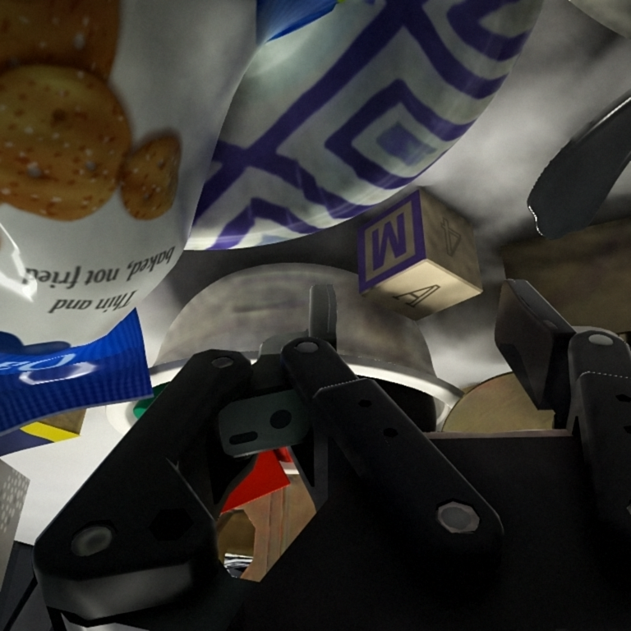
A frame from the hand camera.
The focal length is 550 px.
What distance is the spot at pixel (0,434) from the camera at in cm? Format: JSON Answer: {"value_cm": 16.3}
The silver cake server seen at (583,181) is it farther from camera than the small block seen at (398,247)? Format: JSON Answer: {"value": false}
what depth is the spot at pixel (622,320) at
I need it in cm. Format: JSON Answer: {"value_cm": 18.4}
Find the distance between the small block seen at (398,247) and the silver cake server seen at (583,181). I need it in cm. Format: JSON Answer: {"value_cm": 6.1}
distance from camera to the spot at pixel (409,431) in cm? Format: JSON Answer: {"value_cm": 8.6}
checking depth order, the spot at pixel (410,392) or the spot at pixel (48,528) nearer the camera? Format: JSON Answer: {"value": "spot at pixel (48,528)"}
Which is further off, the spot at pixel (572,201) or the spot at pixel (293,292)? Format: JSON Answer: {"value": "spot at pixel (293,292)"}
